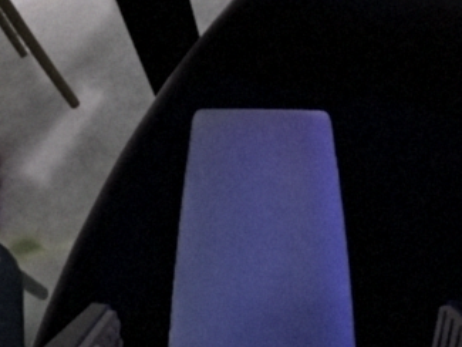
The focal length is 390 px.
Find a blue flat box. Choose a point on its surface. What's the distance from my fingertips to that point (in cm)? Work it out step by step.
Where the fingertips would meet: at (280, 332), depth ≈ 10.0 cm
Blue flat box: at (232, 293), depth ≈ 11.7 cm
Forward = object depth - fingertip depth = 11.7 - 10.0 = 1.7 cm
Right of the fingertips ≈ -1.4 cm
Down from the fingertips ≈ -0.6 cm
Total distance = √(forward² + right² + down²) = √(1.7² + (-1.4)² + (-0.6)²) = 2.3 cm
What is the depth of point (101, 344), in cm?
7.4
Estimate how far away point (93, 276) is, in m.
0.14
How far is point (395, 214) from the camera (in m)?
0.15
